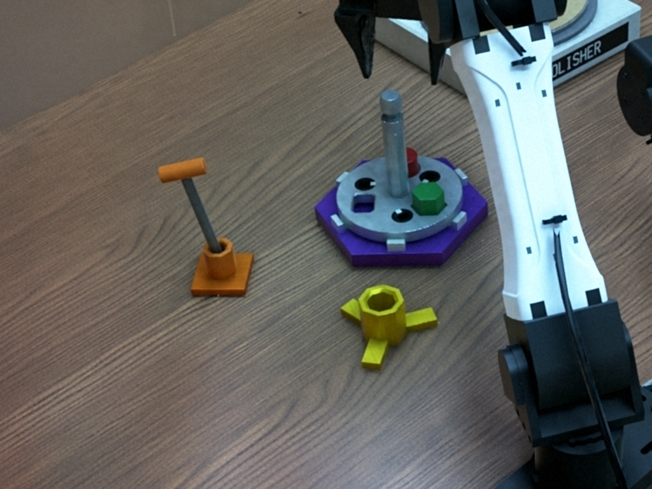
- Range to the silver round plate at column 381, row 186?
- 1320 mm
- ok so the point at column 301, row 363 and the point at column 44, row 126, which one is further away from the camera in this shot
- the point at column 44, row 126
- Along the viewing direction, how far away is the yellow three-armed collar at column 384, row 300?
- 1209 mm
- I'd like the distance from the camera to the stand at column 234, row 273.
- 1282 mm
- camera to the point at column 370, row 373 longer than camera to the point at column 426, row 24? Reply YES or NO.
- YES
